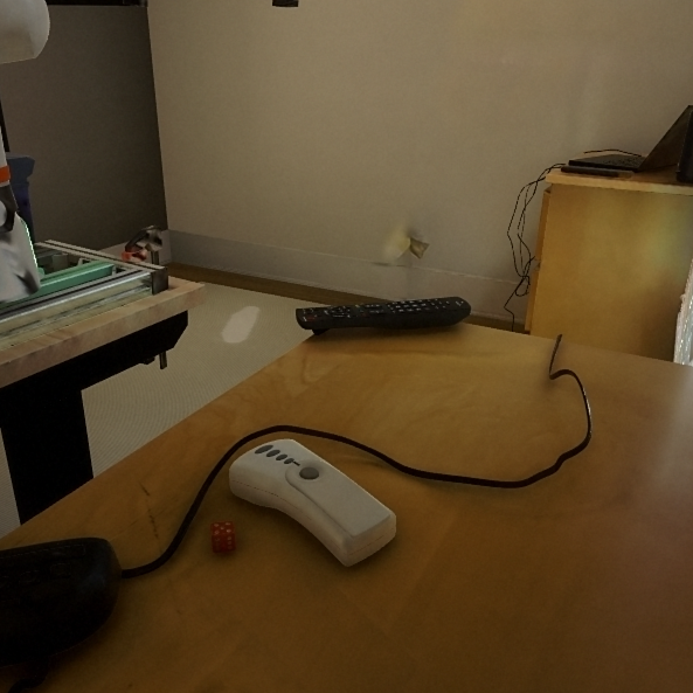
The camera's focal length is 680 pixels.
- How far from the spot at pixel <166, 302> is the black cord at <386, 458>?
A) 63.8 centimetres B) 31.3 centimetres
- A)
- How far back from the lens is the black tv remote at <320, 320>?
A) 39.1 centimetres B) 156.7 centimetres C) 313.5 centimetres D) 78.3 centimetres
- D)
- Which is closer to the camera if you compare the spot at pixel <15, 381> and the white remote at <352, 534>?
A) the spot at pixel <15, 381> B) the white remote at <352, 534>
- B)
- need distance the white remote at <352, 534> to the black tv remote at <320, 320>
A) 130.7 centimetres B) 87.1 centimetres C) 58.1 centimetres D) 38.7 centimetres
- D)
- What's the camera depth reading for the spot at pixel <417, 304>?
A) 143.1 centimetres B) 83.6 centimetres C) 419.5 centimetres D) 245.0 centimetres
- B)
- Give the depth of the black cord at <386, 458> relative to the camera.
A) 38.4 centimetres B) 54.6 centimetres
- B)
